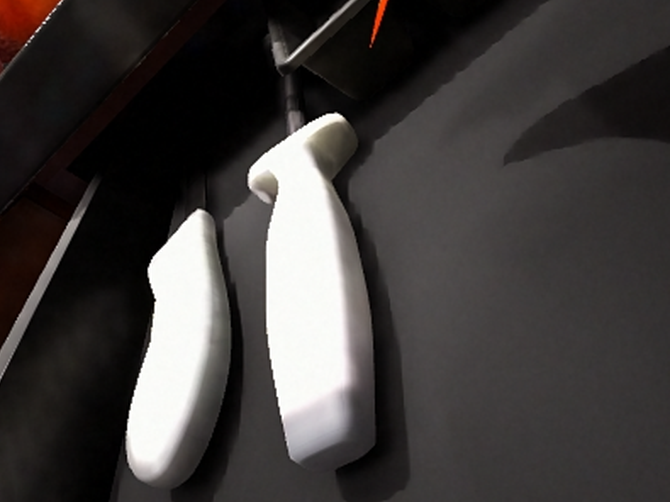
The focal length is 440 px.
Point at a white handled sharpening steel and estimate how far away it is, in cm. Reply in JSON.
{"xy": [340, 397], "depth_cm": 9.5}
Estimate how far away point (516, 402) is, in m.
0.09
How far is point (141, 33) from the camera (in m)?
0.22
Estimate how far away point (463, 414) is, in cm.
9.4
